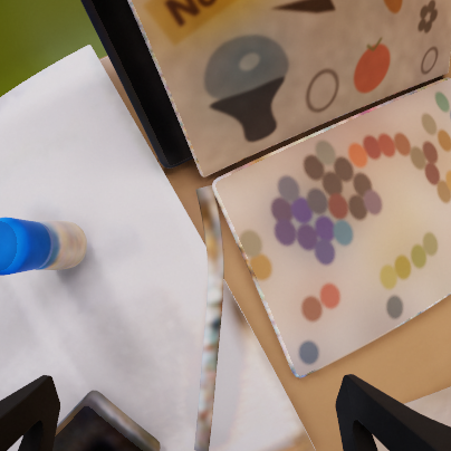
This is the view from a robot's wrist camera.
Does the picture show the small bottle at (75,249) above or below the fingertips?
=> In the picture, the small bottle at (75,249) is above the fingertips.
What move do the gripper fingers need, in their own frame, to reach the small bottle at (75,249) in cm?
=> The fingertips will meet the small bottle at (75,249) after a gripper-frame move of 6.4 cm left, 1.0 cm up and 9.0 cm forward.
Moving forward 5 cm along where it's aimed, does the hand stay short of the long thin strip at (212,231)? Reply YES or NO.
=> YES
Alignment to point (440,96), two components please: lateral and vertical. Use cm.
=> Aiming the tool tip at point (440,96) without moving forward requires 17.0 cm right and 10.4 cm up.
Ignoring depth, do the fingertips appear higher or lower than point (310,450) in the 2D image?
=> The fingertips are higher in the 2D image.
